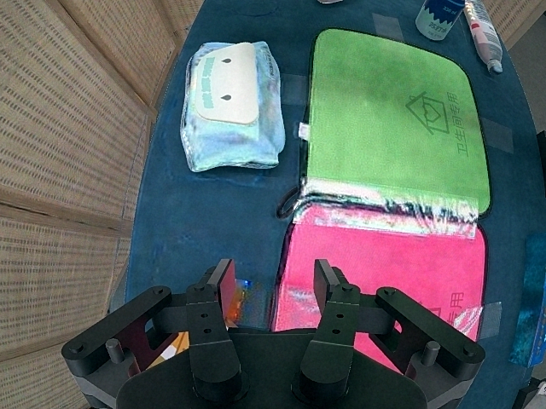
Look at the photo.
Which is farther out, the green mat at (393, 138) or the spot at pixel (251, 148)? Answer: The green mat at (393, 138).
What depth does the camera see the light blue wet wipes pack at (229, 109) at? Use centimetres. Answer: 26.3 cm.
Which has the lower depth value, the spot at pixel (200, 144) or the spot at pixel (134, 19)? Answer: The spot at pixel (200, 144).
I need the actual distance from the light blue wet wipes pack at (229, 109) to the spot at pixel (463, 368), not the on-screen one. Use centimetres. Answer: 28.1 cm.
